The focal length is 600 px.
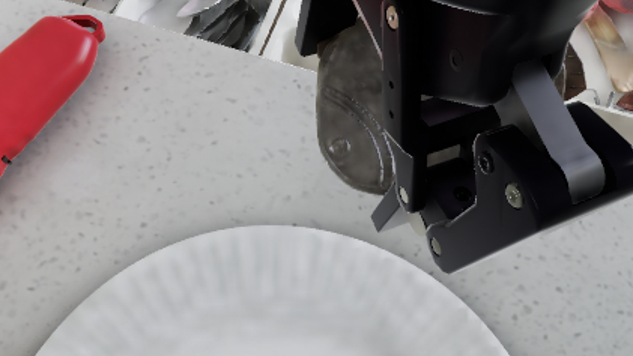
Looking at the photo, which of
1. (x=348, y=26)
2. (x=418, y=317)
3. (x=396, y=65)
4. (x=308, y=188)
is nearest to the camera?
(x=396, y=65)

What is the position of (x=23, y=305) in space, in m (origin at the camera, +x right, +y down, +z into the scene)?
(-0.132, 0.057, 0.276)

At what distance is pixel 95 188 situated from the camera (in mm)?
301

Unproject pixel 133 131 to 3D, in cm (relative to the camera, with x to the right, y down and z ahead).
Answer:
(-9.5, -2.4, 31.5)

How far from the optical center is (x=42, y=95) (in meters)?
0.299

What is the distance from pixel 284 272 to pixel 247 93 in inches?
4.12

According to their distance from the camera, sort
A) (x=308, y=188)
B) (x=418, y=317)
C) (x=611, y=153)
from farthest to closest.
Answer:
(x=308, y=188) > (x=418, y=317) > (x=611, y=153)

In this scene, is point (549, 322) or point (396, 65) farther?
point (549, 322)

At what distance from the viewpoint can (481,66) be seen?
12.3 cm

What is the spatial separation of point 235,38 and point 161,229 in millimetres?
289

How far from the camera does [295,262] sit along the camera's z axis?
10.87 inches

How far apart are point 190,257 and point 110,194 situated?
0.058 meters

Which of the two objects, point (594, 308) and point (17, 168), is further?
point (17, 168)

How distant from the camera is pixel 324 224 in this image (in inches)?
11.65

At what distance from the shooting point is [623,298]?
0.284 meters

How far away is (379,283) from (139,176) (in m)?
0.130

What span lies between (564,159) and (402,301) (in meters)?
0.162

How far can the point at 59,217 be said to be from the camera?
29.4cm

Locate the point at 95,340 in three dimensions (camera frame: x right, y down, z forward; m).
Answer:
(-0.094, 0.069, 0.260)

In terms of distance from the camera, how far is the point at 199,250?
27.4 centimetres

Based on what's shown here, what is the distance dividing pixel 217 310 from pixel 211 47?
0.149 m

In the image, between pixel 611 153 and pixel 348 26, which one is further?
pixel 348 26

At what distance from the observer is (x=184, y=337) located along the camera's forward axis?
10.51 inches
